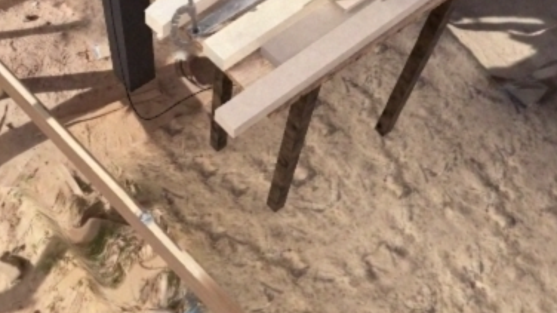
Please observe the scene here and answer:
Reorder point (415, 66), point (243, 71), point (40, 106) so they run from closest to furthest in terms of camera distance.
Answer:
point (243, 71), point (40, 106), point (415, 66)

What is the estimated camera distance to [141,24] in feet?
7.75

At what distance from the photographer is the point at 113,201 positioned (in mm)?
1956

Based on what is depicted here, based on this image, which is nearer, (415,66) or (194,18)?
(194,18)

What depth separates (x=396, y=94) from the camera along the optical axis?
2.48 m

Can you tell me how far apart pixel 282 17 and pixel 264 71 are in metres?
0.16

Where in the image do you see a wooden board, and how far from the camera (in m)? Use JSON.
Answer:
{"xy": [298, 36], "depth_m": 1.713}

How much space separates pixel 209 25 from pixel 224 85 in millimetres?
444

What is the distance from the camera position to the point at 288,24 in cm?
175.4

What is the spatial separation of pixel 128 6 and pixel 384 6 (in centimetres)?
94.4

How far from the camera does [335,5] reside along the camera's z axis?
1.78m

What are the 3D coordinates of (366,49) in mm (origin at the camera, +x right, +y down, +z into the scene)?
(229, -284, 1761)

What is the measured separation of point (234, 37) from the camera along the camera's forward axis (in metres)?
1.67

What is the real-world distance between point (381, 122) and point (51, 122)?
52.41 inches

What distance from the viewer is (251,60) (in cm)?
169.8

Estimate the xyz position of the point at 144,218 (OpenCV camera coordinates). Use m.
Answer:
(-0.403, 0.186, 1.836)

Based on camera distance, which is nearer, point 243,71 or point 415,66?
point 243,71

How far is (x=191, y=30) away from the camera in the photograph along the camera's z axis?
1.71m
